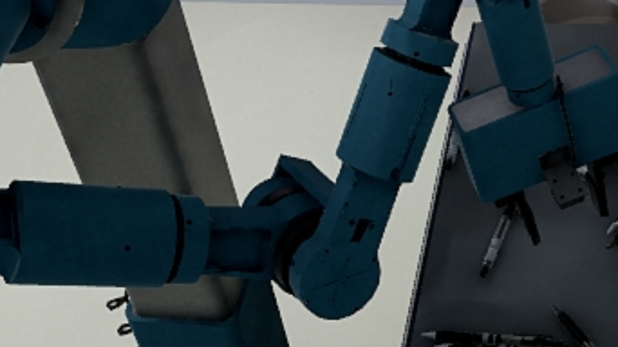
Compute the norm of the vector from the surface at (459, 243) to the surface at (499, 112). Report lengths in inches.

~13.1 inches

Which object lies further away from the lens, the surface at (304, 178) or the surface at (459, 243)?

The surface at (459, 243)

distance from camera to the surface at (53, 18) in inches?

~41.7 inches

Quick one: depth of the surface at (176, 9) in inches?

~51.7 inches

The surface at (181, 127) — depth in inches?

~52.8 inches

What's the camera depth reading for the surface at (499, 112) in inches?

~41.6 inches

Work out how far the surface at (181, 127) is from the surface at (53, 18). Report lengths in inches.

~12.0 inches

